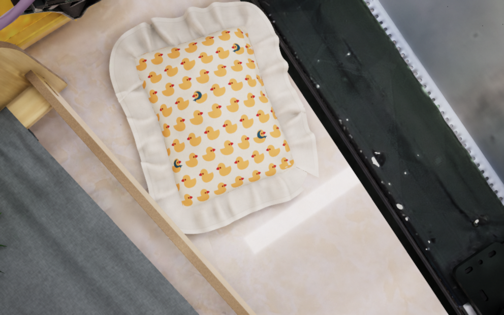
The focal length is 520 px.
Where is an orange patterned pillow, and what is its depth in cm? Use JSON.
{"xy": [203, 67], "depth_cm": 61.9}
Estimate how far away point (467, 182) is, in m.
0.657
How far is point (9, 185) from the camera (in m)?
0.570
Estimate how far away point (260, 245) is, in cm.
64.8
